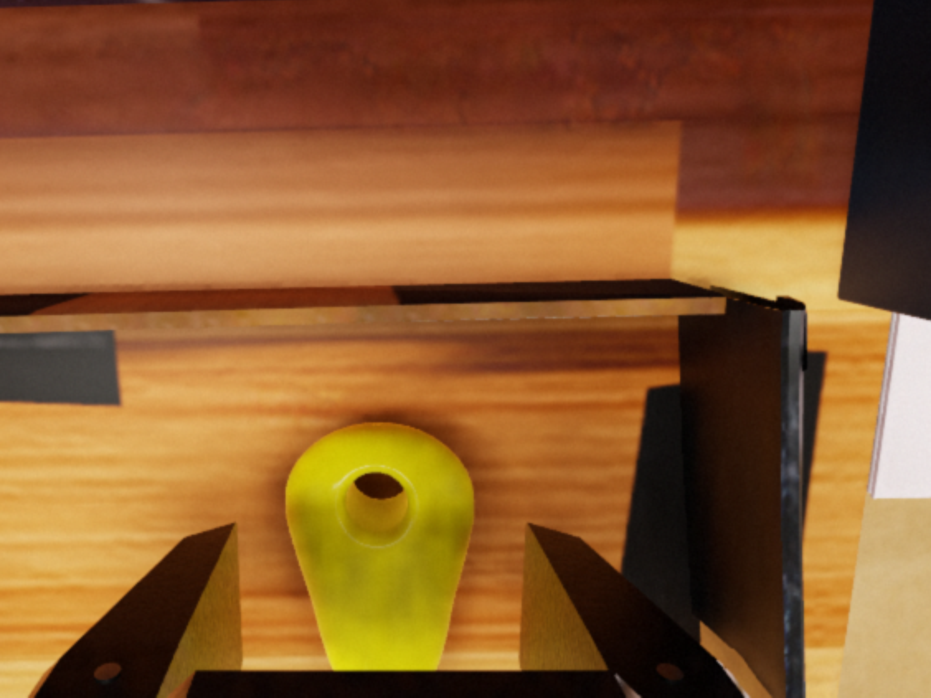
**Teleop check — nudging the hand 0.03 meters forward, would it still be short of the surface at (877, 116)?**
no

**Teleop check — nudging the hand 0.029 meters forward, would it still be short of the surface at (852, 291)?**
no

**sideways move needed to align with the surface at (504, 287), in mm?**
Estimate: 20 millimeters to the right.

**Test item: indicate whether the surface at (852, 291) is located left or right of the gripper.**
It's right for the surface at (852, 291).

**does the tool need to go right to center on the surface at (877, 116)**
yes

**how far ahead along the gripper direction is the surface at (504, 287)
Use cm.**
The surface at (504, 287) is 1 centimeter ahead.

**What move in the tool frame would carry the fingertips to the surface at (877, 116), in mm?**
It's 77 millimeters to the right, 75 millimeters up and 12 millimeters forward in the gripper's frame.

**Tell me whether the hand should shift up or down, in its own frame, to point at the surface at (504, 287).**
The gripper should go up.

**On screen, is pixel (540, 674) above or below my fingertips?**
Pixel (540, 674) appears below the fingertips in the photo.

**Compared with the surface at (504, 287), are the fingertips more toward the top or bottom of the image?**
The fingertips are nearer the bottom of the image than the surface at (504, 287).

